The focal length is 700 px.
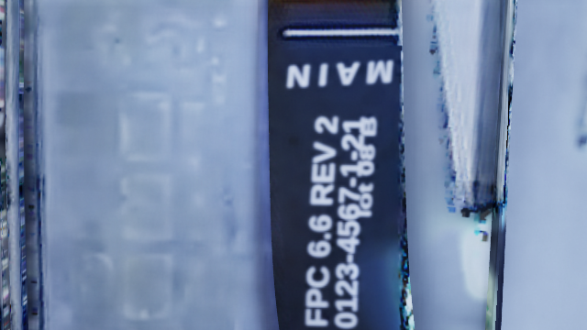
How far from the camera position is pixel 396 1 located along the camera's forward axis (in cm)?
9.4

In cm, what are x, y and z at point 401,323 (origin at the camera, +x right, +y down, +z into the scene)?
(1.4, 2.1, 9.3)

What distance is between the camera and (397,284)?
0.304 ft

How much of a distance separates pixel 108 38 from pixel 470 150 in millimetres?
54

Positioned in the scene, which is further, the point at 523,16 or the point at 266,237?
the point at 523,16

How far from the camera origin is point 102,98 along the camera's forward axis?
99 mm

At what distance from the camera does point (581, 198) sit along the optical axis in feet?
0.502

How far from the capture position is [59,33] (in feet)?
0.322

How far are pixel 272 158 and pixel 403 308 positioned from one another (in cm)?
2.6

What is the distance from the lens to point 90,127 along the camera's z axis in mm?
100

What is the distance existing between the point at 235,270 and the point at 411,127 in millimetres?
33

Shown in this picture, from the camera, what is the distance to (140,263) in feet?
0.335

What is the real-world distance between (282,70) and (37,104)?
0.117 feet

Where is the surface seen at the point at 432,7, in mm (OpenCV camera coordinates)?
(20, -22, 100)

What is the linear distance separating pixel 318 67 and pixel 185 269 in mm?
35

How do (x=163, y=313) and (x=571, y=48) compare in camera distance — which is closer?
(x=163, y=313)

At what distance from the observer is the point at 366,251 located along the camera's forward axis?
9.3cm

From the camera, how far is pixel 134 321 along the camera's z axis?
0.103m

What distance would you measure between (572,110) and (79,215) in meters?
0.105

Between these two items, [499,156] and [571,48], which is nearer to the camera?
[499,156]

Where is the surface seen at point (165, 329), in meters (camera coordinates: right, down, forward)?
(-0.019, 0.024, 0.103)
